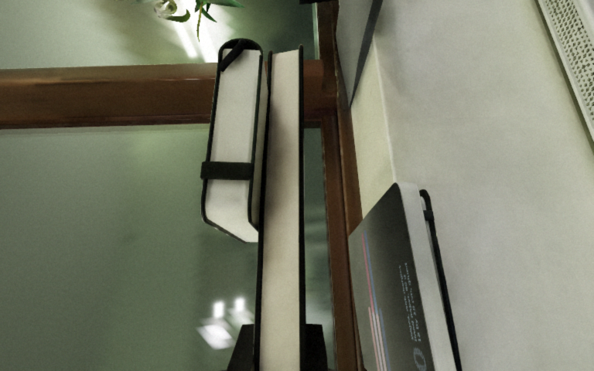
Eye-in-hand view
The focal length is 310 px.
Which way is the book at (414,302) from the gripper, left or right?
[A] left
[B] right
Answer: B
how much distance between gripper fingers and the point at (520,318)
[A] 8.5 inches
[B] 15.9 inches
[C] 56.0 inches
[D] 29.8 inches
Answer: A
distance gripper fingertips→the point at (462,170)?
[A] 9.2 inches
[B] 12.9 inches
Answer: A
Tell me how to nudge the arm so it's aiming right at the point at (578,105).
[A] right: 10.8 inches, up: 5.3 inches
[B] left: 10.8 inches, up: 5.3 inches
[C] right: 10.8 inches, down: 5.3 inches
[D] left: 10.8 inches, down: 5.3 inches
Answer: A
Up or down, and how much, to bring the fingers in line with the book at (414,302) in the wrist camera picture, in inches?
Answer: up: 0.1 inches
